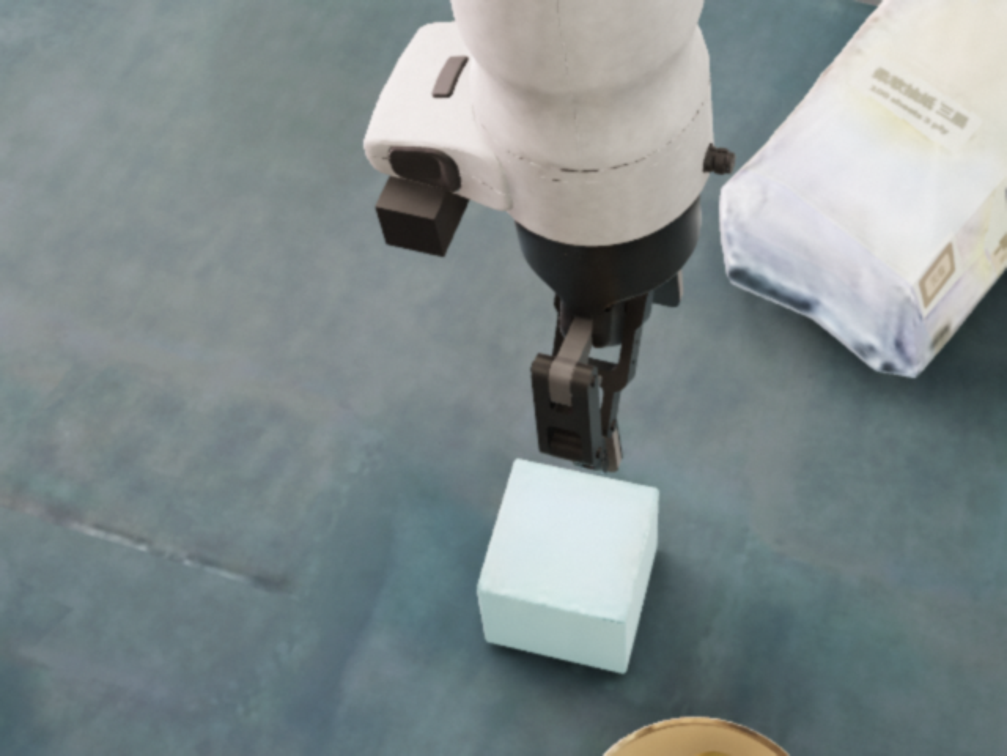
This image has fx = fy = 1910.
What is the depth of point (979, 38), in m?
1.004
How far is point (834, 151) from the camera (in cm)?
97.8
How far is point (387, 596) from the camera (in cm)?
96.4
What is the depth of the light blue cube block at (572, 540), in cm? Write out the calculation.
Physical size ~ 9.3 cm
Endpoints: (546, 654), (588, 474)
Size in pixels = sqrt((588 - 546)**2 + (654 - 474)**2) = 185 px
Distance = focal length * physical size / size in pixels = 1910 * 9.3 / 185 = 96.0 cm
